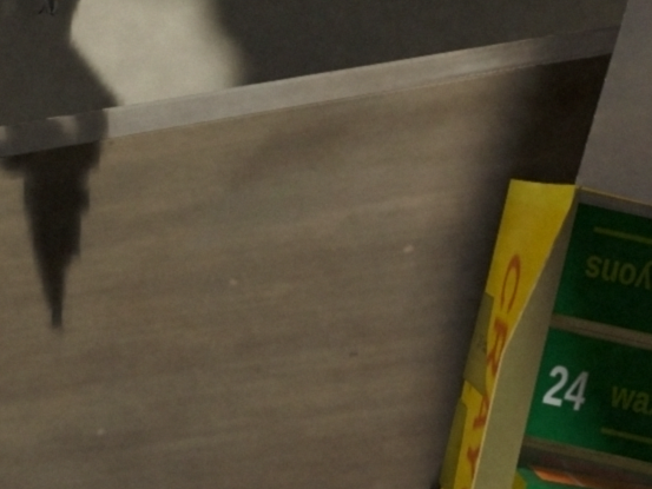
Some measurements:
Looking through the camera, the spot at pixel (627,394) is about 33 centimeters away.
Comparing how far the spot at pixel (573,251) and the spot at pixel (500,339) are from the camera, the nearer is the spot at pixel (573,251).
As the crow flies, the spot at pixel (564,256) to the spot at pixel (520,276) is 4 centimeters.
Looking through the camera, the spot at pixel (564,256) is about 32 centimeters away.
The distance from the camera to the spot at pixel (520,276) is 37 centimeters.
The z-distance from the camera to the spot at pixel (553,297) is 32 centimeters.
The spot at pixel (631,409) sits 33 centimeters from the camera.
